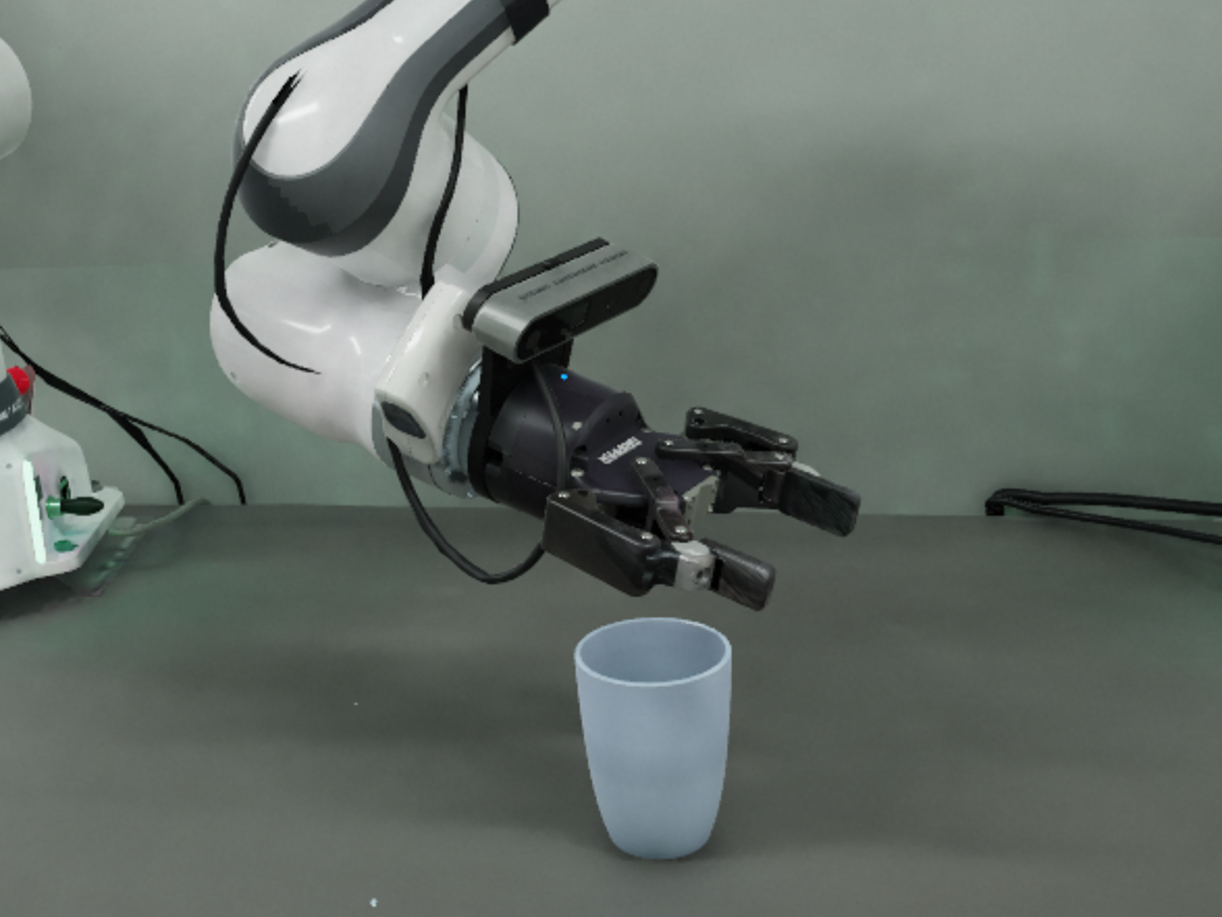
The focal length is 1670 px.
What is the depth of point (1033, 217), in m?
1.172
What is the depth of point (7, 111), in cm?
118.0
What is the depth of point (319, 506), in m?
1.382
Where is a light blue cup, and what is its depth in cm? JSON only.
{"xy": [645, 755], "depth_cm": 81.3}
